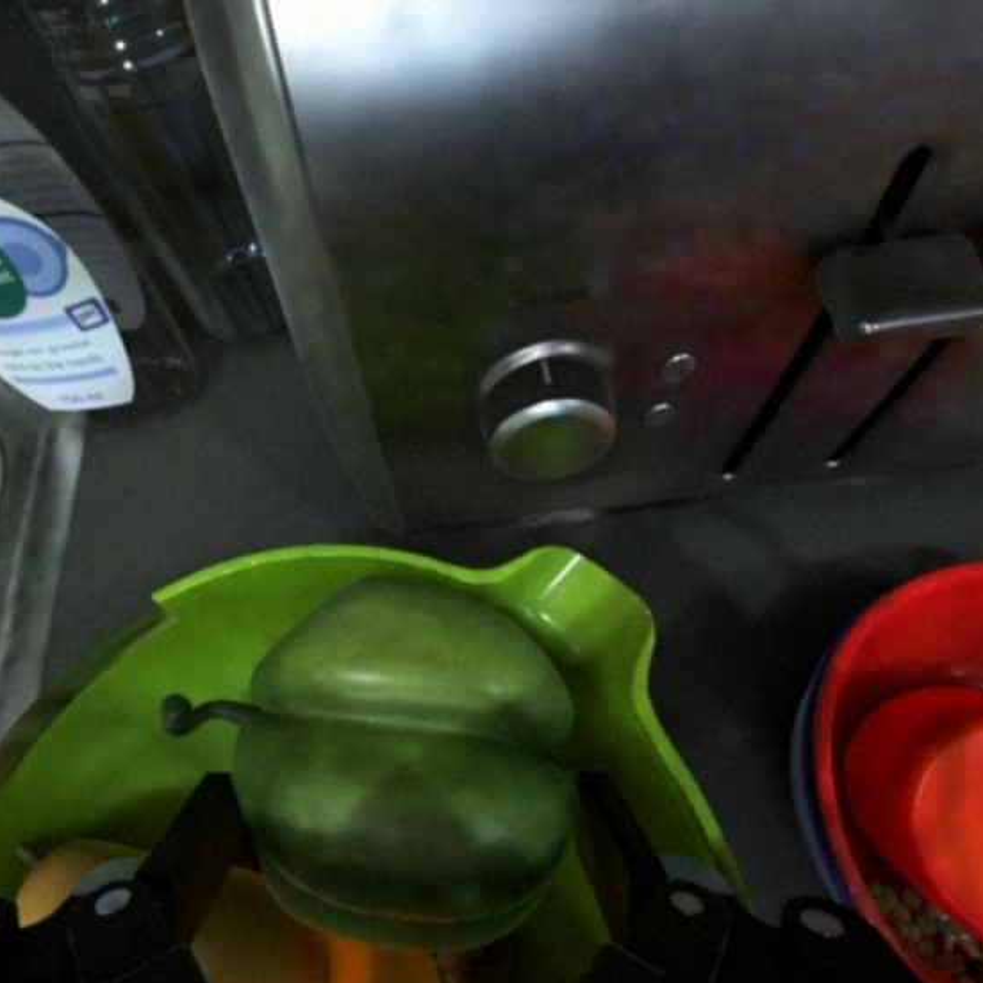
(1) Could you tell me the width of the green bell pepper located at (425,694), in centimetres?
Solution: Probably around 7.5cm.
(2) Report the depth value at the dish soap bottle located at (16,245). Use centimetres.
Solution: Depth: 18.5cm.
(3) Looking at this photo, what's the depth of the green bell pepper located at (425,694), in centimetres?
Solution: The camera is 11.8cm from the green bell pepper located at (425,694).
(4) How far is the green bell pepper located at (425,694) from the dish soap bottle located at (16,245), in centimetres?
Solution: I'd say 20.0cm.
